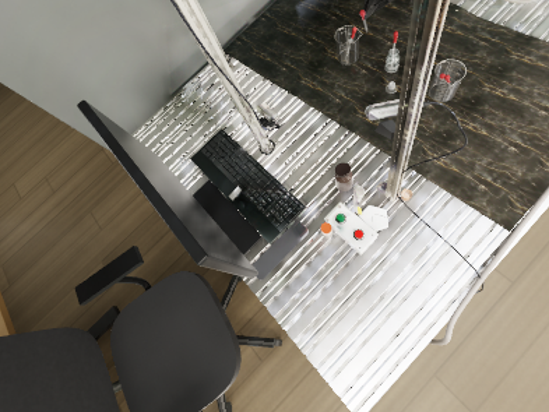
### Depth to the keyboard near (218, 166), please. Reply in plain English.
About 1100 mm from the camera.

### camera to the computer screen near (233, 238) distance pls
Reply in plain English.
1030 mm.

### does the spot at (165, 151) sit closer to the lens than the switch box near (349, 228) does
no

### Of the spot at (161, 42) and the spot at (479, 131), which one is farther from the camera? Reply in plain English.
Farther: the spot at (161, 42)

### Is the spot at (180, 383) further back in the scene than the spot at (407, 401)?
no

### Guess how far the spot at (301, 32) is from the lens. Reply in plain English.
Approximately 1207 mm.

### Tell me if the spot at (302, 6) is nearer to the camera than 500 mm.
no

